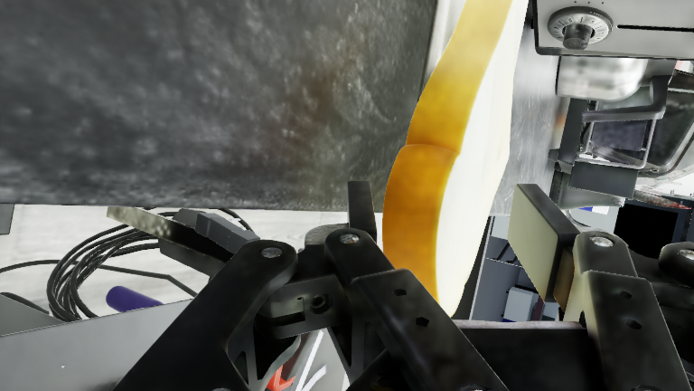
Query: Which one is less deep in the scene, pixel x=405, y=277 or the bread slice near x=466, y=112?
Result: Pixel x=405, y=277
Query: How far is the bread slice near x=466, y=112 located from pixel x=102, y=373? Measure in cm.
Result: 22.3 centimeters
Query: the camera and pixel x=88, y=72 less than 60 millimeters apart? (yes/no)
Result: No
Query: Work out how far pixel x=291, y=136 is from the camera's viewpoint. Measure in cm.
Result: 15.1 centimeters
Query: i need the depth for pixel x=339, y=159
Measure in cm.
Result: 18.3 centimeters
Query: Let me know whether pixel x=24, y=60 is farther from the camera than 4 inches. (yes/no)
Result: No
